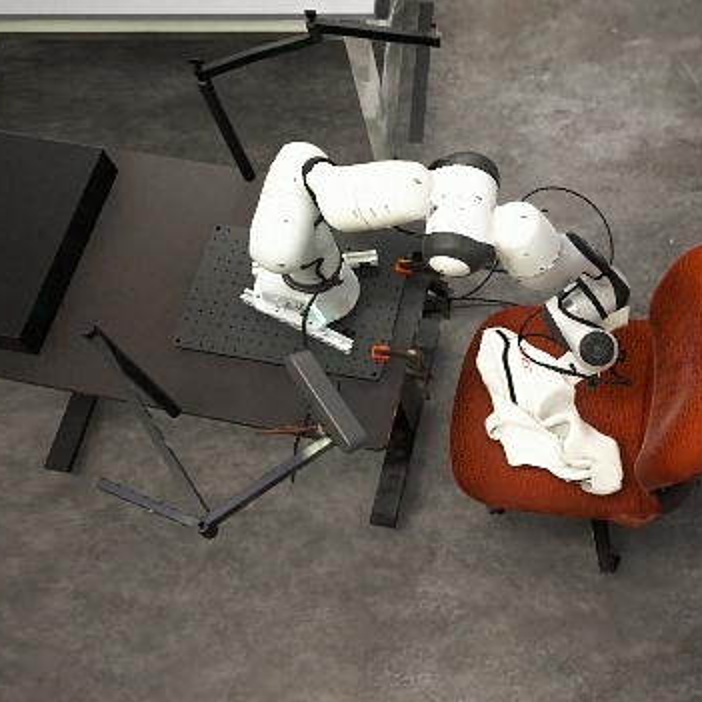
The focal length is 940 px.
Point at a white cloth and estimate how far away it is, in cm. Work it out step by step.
Position in the image: (551, 439)
Endpoints: (504, 447), (575, 391)
Apparent size = sqrt((575 - 504)^2 + (447 - 391)^2) = 90 px
Actual size: about 20.9 cm
Depth = focal length * actual size / apparent size = 940 * 20.9 / 90 = 218.3 cm
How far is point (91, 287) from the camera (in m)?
2.07
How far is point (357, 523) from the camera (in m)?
2.60
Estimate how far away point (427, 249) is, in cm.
153.0
